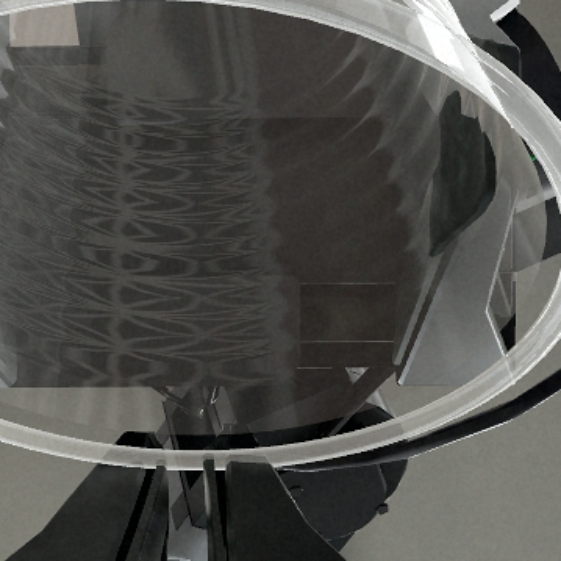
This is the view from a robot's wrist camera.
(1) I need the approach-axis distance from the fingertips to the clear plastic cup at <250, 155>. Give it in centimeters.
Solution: Roughly 2 cm.
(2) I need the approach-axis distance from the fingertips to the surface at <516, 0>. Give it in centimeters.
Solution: Roughly 6 cm.
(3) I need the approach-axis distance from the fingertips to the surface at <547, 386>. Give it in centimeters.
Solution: Roughly 7 cm.
